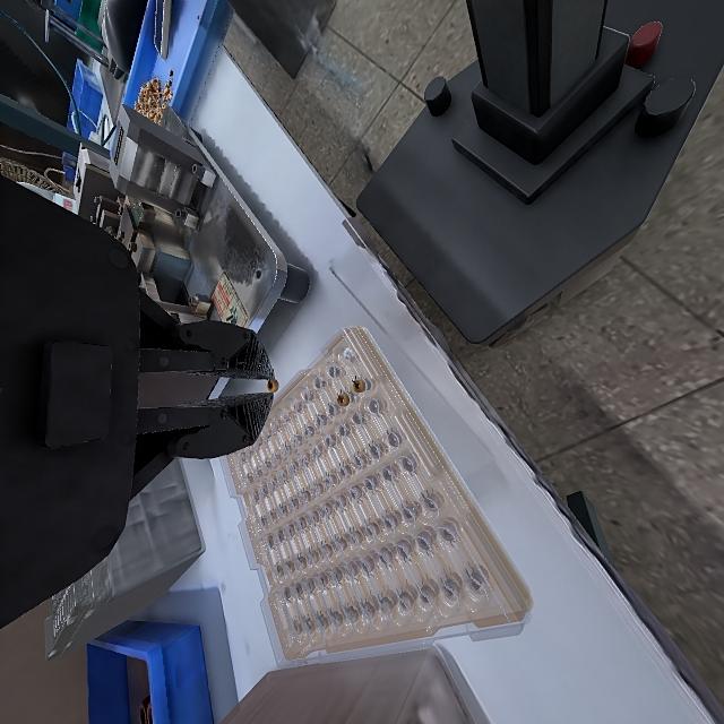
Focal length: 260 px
gripper-frame in-plane TCP move to the pocket tray at (367, 533) = 75 millimeters to the right, 106 millimeters down.
